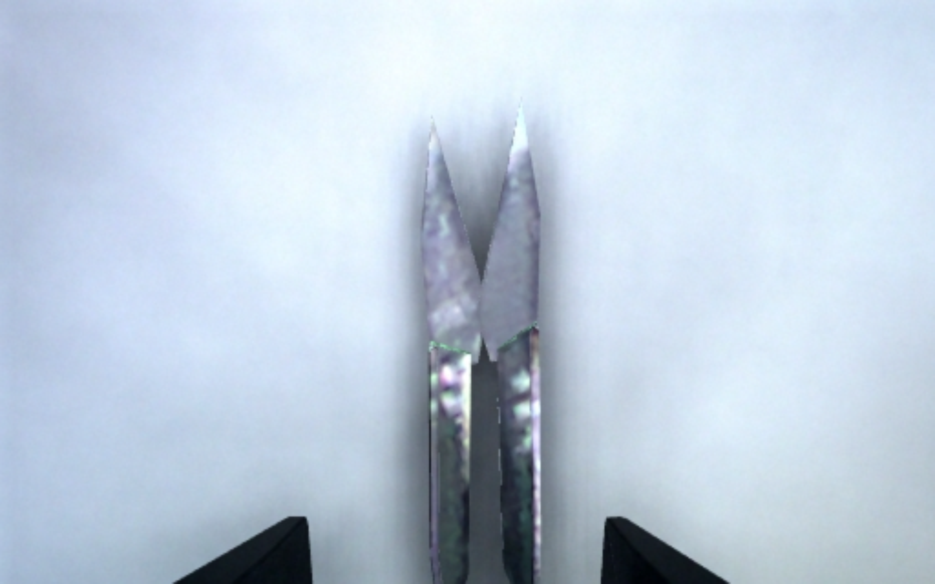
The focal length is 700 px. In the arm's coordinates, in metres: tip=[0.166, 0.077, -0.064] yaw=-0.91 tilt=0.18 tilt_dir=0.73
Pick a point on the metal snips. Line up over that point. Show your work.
Metal snips: pixel (455, 351)
Going straight down, the gripper lands at: (459, 508)
Gap right in the image ≈ -0.001 m
Gap up in the image ≈ 0.027 m
Image right, in the arm's axes = (cos(yaw), sin(yaw)) = (cos(-0.91), sin(-0.91)) = (0.614, -0.790)
Image up, in the arm's axes = (-sin(yaw), cos(yaw)) = (0.790, 0.614)
Move = gap right × image right + gap up × image up = -0.001 × (0.614, -0.790) + 0.027 × (0.790, 0.614) = (0.021, 0.017) m
Goal = tip + move = (0.166, 0.077) + (0.021, 0.017) = (0.187, 0.094) m
Length of the move = √(0.021² + 0.017²) = 0.027 m
Lined up to begin with (within 0.02 m)? 0.027 ≥ 0.02, so no
